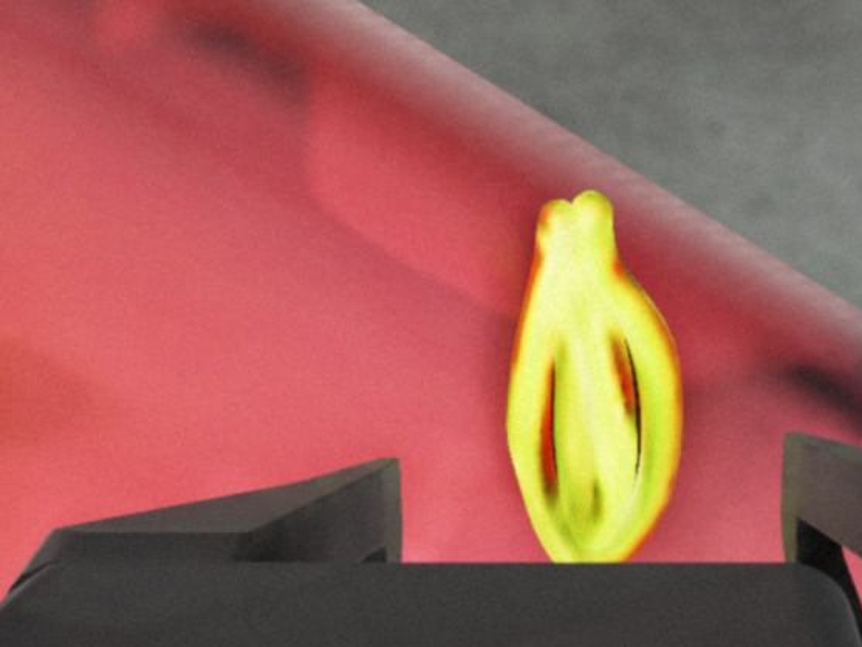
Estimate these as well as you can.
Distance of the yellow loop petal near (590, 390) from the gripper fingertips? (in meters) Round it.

Estimated at 0.03 m.

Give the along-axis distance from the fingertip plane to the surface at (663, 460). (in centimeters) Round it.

3 cm.

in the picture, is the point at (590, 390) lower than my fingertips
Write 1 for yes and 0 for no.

0.

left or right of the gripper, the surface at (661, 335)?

Right, judging by the image.

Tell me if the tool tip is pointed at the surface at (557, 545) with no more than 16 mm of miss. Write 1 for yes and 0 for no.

0

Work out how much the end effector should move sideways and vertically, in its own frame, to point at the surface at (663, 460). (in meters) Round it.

The gripper should go 0.01 m right and 0.01 m down.

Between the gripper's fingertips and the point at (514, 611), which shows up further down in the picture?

In the picture, the point at (514, 611) appears further down.

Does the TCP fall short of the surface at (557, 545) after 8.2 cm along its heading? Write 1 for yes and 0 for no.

0

